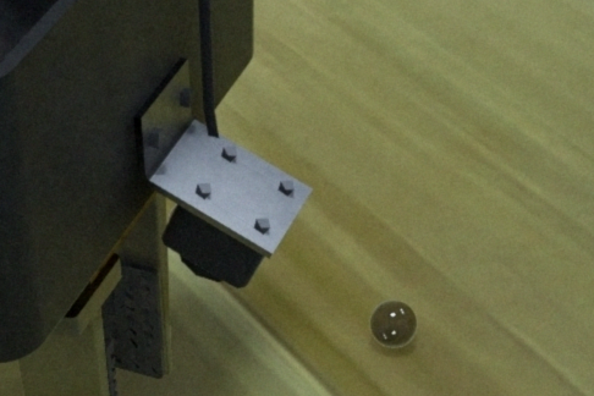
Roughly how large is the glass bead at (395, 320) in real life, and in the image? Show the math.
Real span: about 1.4 cm
Endpoints: (376, 340), (410, 306)
Apparent span = sqrt((410 - 376)^2 + (340 - 306)^2) = 48 px
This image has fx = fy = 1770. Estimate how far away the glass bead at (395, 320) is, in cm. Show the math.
Depth = focal length * real span / apparent span = 1770 * 1.4 / 48 = 51.6 cm
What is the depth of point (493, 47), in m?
0.669
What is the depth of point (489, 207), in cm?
59.1
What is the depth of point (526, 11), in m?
0.688
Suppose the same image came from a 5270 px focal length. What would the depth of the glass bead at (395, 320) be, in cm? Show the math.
Depth = focal length * real span / apparent span = 5270 * 1.4 / 48 = 153.7 cm
